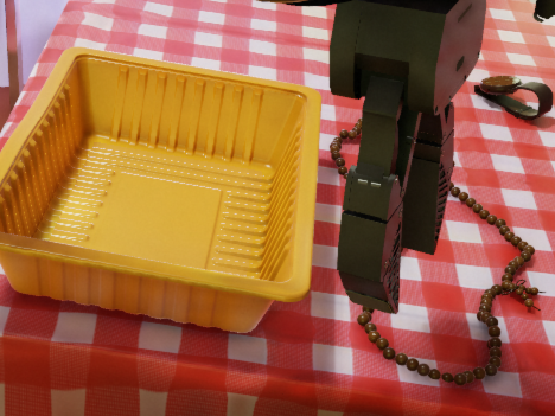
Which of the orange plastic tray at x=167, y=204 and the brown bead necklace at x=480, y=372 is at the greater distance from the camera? Farther: the orange plastic tray
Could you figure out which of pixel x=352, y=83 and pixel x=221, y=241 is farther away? The more distant is pixel x=221, y=241.
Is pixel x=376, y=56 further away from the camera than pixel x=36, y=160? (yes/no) No.
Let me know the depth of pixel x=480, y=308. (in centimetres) Roughly 67.0 cm from the viewpoint.
